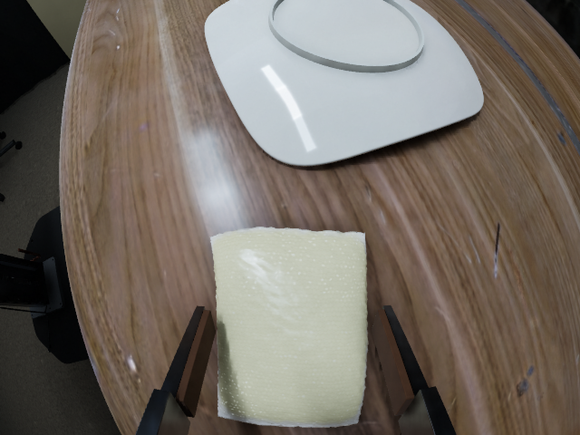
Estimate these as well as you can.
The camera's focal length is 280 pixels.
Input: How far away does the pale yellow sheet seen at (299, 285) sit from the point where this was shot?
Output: 12.5 cm
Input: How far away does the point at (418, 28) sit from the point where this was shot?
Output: 16.9 cm
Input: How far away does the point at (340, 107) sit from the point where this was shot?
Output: 15.5 cm
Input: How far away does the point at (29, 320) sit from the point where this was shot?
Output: 90.9 cm
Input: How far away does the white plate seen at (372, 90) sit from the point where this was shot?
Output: 15.6 cm
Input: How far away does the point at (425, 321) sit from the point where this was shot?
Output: 13.8 cm
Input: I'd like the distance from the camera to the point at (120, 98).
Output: 18.1 cm
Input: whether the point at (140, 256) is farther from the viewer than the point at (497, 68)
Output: no
